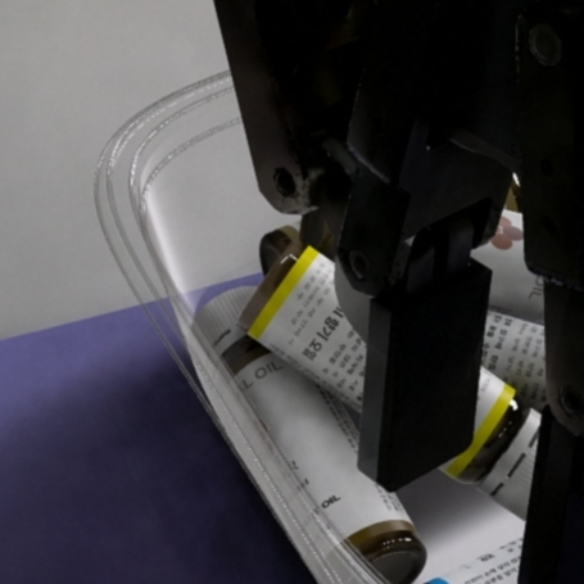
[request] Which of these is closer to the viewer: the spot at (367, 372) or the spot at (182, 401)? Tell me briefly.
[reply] That's the spot at (367, 372).
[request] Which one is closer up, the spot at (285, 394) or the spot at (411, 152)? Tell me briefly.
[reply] Should be the spot at (411, 152).
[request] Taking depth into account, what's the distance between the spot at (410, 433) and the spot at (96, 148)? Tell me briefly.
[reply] About 21.6 cm apart.
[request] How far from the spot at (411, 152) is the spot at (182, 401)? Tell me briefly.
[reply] approx 19.4 cm
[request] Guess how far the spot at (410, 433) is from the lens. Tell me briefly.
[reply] That's 36.0 cm.
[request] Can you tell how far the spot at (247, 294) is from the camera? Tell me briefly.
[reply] Roughly 49.0 cm.
